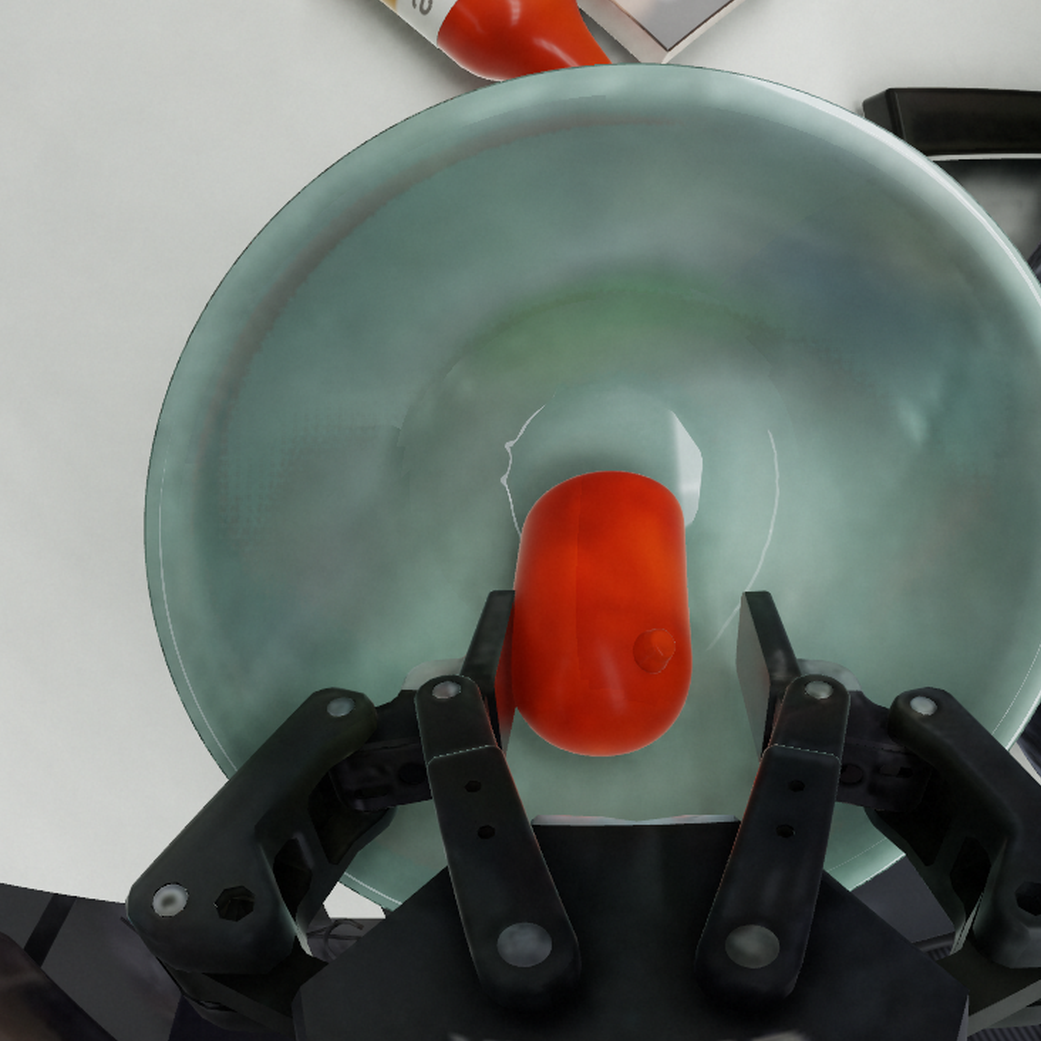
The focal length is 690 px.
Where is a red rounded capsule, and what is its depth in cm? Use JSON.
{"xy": [579, 615], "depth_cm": 13.9}
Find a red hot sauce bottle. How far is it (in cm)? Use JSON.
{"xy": [477, 16], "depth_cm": 11.3}
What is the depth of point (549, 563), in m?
0.149
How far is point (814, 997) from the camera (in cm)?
6.5
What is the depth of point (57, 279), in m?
0.145
